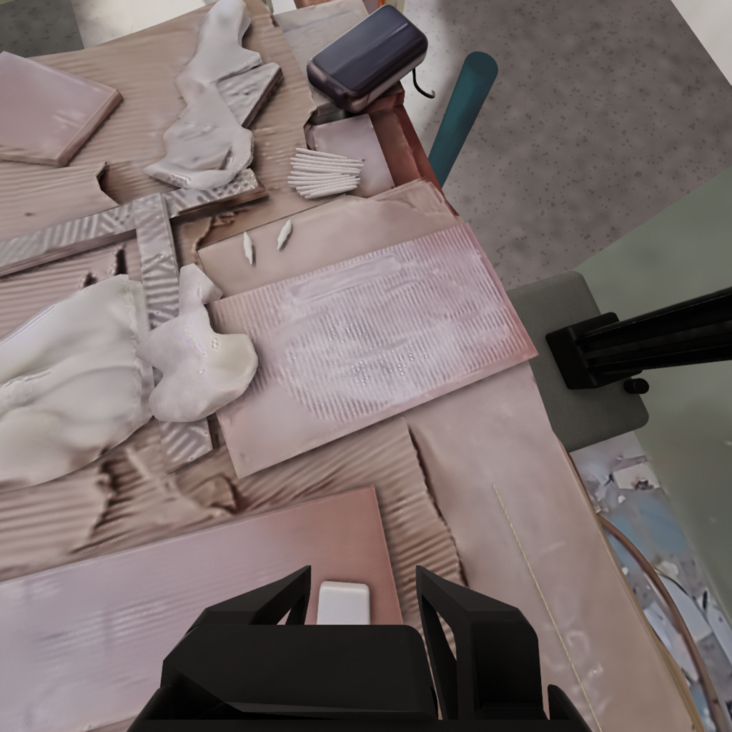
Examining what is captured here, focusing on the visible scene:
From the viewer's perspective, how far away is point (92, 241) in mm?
268

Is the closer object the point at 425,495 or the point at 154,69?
the point at 425,495

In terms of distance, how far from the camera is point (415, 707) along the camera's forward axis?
56mm

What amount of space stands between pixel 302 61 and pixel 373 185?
20.3 cm

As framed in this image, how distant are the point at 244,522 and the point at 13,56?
604mm

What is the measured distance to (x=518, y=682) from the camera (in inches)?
2.99

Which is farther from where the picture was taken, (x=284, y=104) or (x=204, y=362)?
(x=284, y=104)

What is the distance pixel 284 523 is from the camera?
0.214 meters

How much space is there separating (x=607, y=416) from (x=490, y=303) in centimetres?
67.1

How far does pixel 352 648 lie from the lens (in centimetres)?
7.1

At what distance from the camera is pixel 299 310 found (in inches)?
9.76

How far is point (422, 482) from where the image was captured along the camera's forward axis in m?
0.236

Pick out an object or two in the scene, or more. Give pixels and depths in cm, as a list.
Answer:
- grey patterned strip (146,223): 26.7 cm
- dark blue power bank (402,50): 32.6 cm

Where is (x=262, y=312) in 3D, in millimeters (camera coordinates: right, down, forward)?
(-99, -51, 246)

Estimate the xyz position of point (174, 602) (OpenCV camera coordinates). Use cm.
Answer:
(-15.0, 18.5, 20.1)

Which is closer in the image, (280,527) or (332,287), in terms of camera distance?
(280,527)

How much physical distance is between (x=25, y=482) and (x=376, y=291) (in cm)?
33.9

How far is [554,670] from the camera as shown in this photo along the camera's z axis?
220mm
